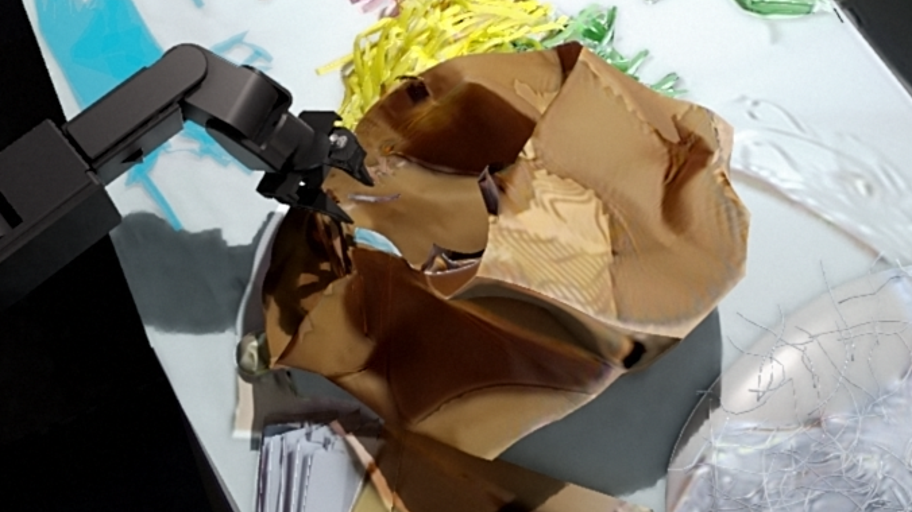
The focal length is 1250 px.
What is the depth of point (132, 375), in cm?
182.2
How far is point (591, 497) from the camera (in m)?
1.251
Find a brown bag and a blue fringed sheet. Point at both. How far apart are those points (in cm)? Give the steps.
Brown bag: pixel (626, 236), depth ≈ 121.6 cm
Blue fringed sheet: pixel (114, 39), depth ≈ 147.1 cm
Offset across the image ≈ 58.1 cm
Depth offset = 147.1 − 121.6 = 25.5 cm
Straight-line distance = √(offset across the image² + depth offset²) = √(58.1² + 25.5²) = 63.4 cm
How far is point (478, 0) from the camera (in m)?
1.453
